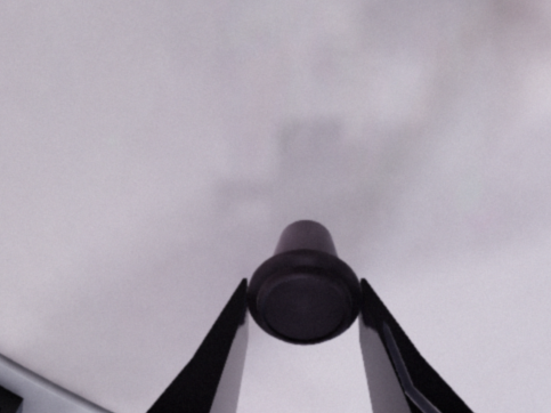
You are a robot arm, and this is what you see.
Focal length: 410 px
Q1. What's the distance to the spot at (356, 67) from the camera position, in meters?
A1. 0.164

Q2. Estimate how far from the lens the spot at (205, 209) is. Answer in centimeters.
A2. 19.6

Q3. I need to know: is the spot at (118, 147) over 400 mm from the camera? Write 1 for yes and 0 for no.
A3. 0

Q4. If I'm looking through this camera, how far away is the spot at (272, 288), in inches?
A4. 4.7

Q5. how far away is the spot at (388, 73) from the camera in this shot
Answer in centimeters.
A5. 16.4

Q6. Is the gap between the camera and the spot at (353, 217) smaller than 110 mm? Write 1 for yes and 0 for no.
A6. 0

